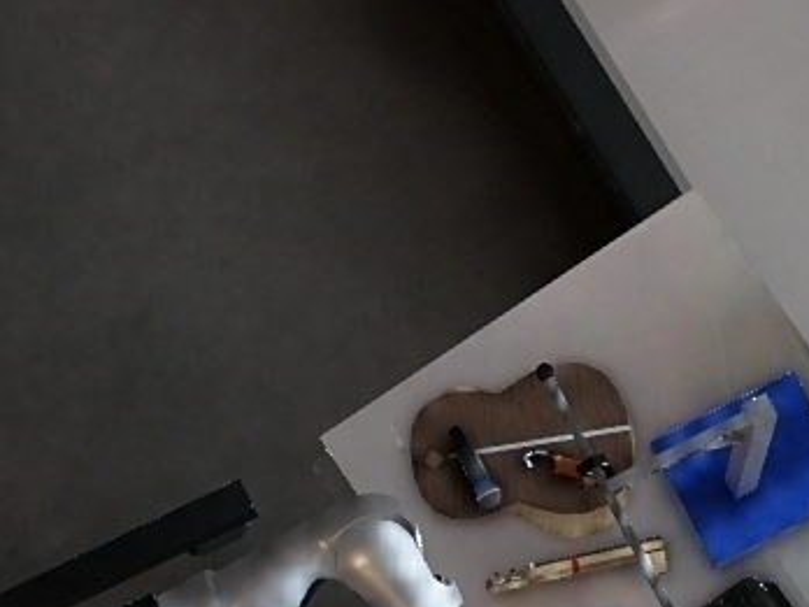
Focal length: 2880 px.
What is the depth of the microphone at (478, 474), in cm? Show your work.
Actual size ~ 8.0 cm
Endpoints: (453, 425), (494, 506)
Apparent size = sqrt((494 - 453)**2 + (506 - 425)**2) = 91 px
Depth = focal length * actual size / apparent size = 2880 * 8.0 / 91 = 253.2 cm
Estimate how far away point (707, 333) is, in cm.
251.0
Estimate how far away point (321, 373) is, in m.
3.26
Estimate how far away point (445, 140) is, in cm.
332.6
